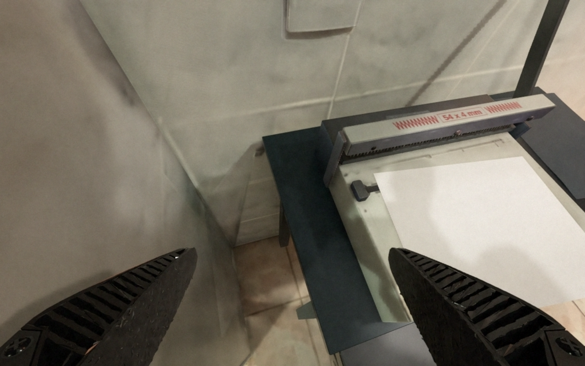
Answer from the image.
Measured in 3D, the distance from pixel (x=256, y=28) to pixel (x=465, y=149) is 15.8 inches.
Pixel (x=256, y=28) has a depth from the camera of 13.3 inches.
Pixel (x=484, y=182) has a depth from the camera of 14.8 inches.
